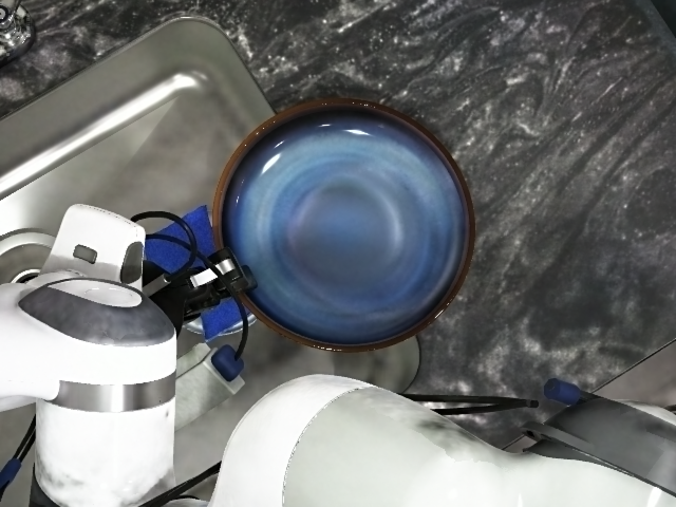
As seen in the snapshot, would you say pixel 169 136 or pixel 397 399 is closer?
pixel 397 399

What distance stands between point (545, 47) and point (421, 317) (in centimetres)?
29.0

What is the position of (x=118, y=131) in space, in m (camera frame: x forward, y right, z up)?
(1.863, -0.209, 0.116)

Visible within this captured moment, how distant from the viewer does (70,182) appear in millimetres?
1854

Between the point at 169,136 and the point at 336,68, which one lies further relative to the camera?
the point at 169,136

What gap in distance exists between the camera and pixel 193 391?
1.441 meters

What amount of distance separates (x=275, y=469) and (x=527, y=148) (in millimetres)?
666

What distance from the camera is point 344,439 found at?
3.645 feet

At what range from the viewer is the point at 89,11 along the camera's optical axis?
1.736m

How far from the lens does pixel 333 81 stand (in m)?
1.734

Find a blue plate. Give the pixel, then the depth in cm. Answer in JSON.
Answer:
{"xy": [399, 224], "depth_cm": 166.3}

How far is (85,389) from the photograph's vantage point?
4.294ft

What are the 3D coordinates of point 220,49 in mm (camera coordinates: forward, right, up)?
(1799, -108, 188)

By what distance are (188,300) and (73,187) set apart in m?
0.376

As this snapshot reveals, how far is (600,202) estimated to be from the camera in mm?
1725

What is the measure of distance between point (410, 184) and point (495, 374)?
0.181 metres

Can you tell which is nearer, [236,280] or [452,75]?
[236,280]

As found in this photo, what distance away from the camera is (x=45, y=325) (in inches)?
52.13
